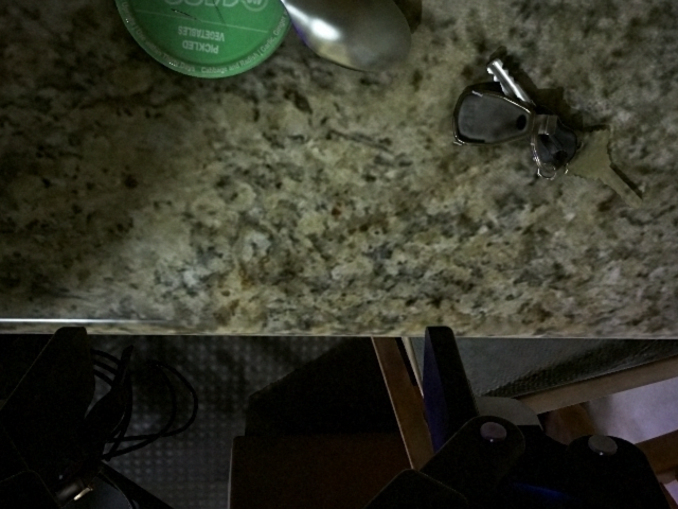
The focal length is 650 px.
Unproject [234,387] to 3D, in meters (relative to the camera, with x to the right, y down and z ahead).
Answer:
(-0.242, 0.308, 1.515)

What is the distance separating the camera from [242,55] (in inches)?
10.33

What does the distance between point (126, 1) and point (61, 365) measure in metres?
0.16

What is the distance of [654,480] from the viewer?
112mm

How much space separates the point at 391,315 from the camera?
343 millimetres

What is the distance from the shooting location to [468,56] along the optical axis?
0.29m

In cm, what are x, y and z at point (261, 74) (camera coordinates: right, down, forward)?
(-3.4, -7.8, 28.3)

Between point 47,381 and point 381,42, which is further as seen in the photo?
point 381,42

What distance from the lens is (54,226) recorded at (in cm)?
30.0

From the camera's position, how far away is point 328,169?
0.30 m

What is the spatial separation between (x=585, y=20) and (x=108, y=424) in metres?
0.60

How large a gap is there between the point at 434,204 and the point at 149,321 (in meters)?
0.15

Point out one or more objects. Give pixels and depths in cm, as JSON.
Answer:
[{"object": "keys", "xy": [475, 116], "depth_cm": 29.7}]

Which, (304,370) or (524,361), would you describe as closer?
(524,361)

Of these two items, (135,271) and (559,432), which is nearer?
(135,271)

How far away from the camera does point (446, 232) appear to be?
0.33 metres

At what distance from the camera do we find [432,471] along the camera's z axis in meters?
0.11

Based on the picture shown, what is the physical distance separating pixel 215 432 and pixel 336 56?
1.43 m
